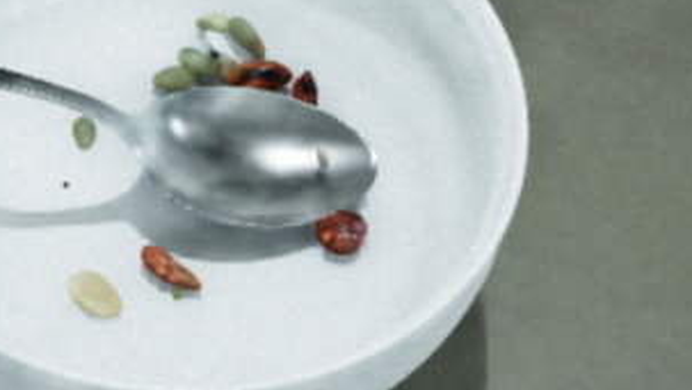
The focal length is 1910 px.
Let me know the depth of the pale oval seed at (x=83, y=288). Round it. The scene depth at the pale oval seed at (x=83, y=288) is 46 centimetres.
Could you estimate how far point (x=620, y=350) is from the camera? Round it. Looking through the camera, point (x=620, y=350) is about 49 centimetres away.
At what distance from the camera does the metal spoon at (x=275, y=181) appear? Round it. From the lens, the metal spoon at (x=275, y=181) is about 49 centimetres away.
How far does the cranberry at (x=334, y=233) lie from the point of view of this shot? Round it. The depth of the cranberry at (x=334, y=233) is 48 centimetres.
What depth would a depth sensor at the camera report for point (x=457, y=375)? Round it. Point (x=457, y=375) is at a depth of 48 centimetres.
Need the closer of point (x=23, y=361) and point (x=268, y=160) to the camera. Comparing how far point (x=23, y=361) and point (x=268, y=160) are from the camera, the nearer is point (x=23, y=361).
